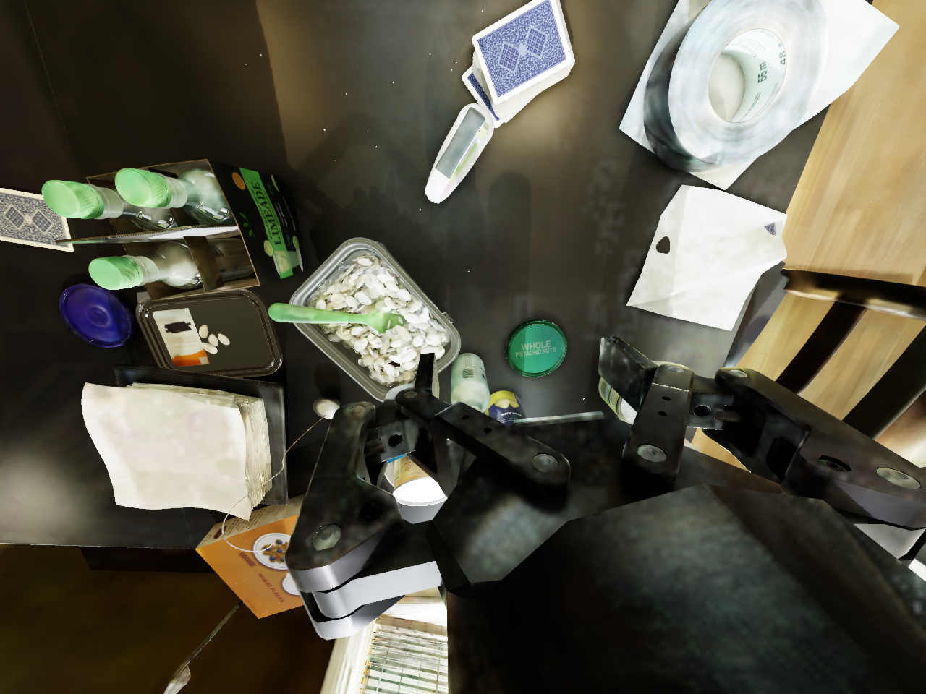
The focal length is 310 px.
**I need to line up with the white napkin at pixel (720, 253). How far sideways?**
right by 32.4 cm

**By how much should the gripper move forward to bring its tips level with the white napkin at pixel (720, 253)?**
~24.8 cm

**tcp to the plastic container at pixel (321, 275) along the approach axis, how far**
~20.9 cm

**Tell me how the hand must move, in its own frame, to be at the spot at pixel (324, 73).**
left by 16.6 cm, up by 21.4 cm, forward by 27.8 cm

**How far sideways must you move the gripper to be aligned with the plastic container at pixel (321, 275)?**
left by 18.0 cm

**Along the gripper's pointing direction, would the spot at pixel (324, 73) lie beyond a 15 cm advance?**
yes

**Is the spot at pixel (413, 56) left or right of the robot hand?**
left

